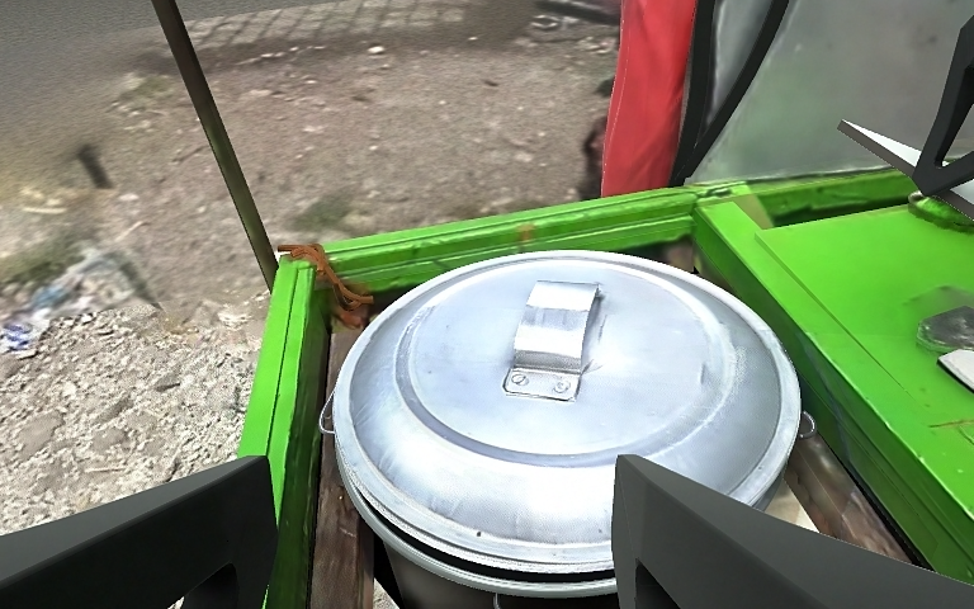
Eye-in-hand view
Q: tool tip to the silver pot lid at (512, 395), distance please
[inches]
A: 11
Q: tool tip to pixel (790, 407), distance please
[inches]
A: 13
Q: tool tip to pixel (462, 525), distance please
[inches]
A: 10
Q: tool tip to pixel (495, 569), distance please
[inches]
A: 10
